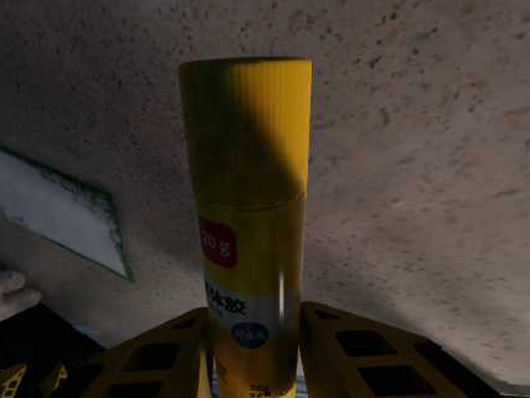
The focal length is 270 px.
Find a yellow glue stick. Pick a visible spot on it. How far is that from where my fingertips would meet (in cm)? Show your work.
Where the fingertips would meet: at (254, 317), depth ≈ 9.0 cm
Yellow glue stick: at (248, 299), depth ≈ 5.7 cm
Forward = object depth - fingertip depth = 5.7 - 9.0 = -3.3 cm
Right of the fingertips ≈ -0.2 cm
Down from the fingertips ≈ -1.9 cm
Distance = sqrt(forward^2 + right^2 + down^2) = sqrt((-3.3)^2 + (-0.2)^2 + (-1.9)^2) = 3.8 cm
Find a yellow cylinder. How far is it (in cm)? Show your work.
Position in the image: (236, 161)
Edge pixels: (244, 58), (244, 208)
Size in pixels = 208 - 58 = 150 px
True size ≈ 2.4 cm
Depth = focal length * true size / size in pixels = 270 * 2.4 / 150 = 4.3 cm
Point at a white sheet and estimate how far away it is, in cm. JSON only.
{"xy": [60, 213], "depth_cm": 31.2}
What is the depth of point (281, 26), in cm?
11.5
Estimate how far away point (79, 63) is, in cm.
16.8
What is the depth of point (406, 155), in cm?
12.8
